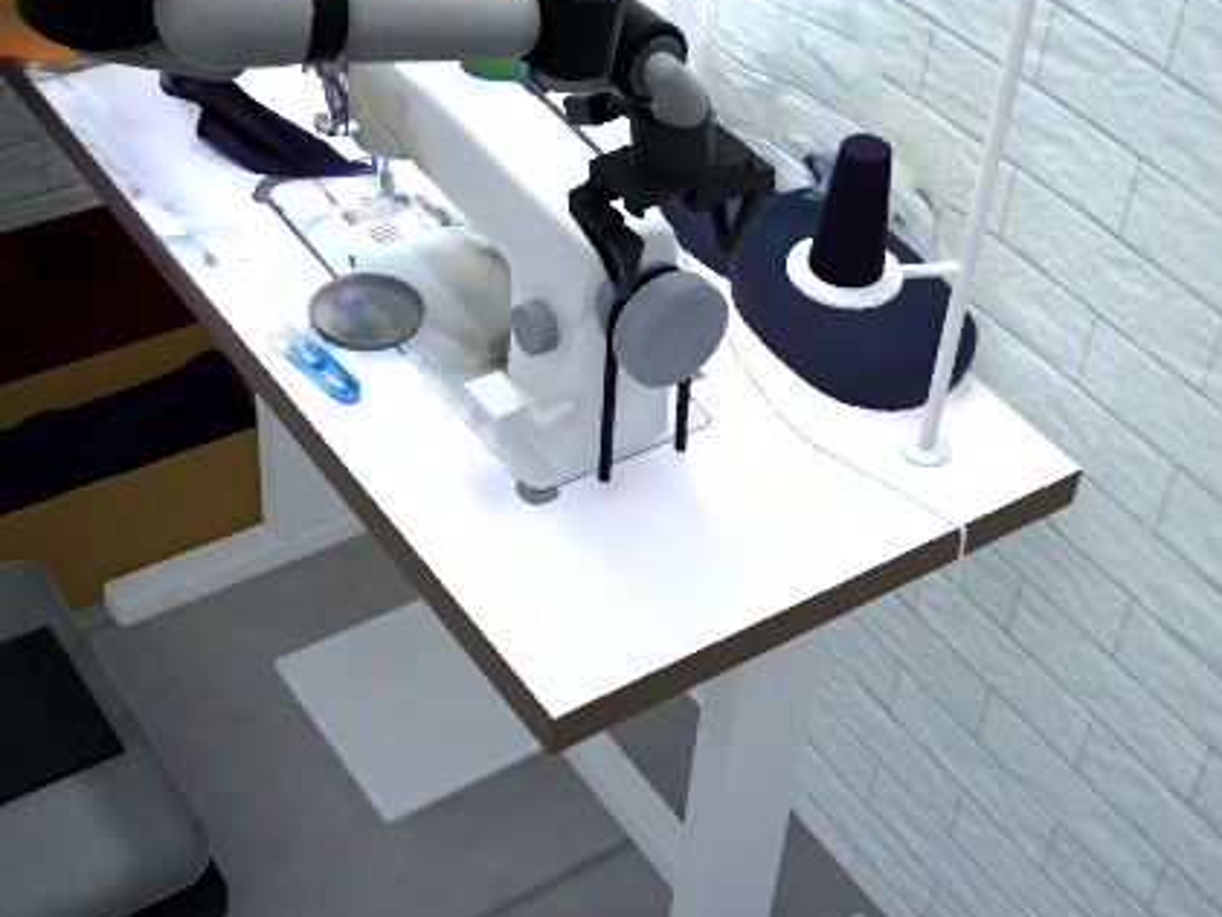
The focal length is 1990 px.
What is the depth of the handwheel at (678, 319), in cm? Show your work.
Real span ≈ 9.0 cm
Edges: (627, 372), (713, 285)
Apparent span = sqrt((713 - 627)^2 + (372 - 285)^2) = 122 px
Distance = focal length * real span / apparent span = 1990 * 9.0 / 122 = 146.8 cm
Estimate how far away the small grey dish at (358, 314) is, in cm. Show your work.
Real span ≈ 10.1 cm
Edges: (307, 311), (426, 311)
Apparent span = 426 - 307 = 119 px
Distance = focal length * real span / apparent span = 1990 * 10.1 / 119 = 168.9 cm
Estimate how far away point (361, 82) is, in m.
1.670
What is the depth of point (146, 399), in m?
2.406
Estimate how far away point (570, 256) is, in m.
1.482
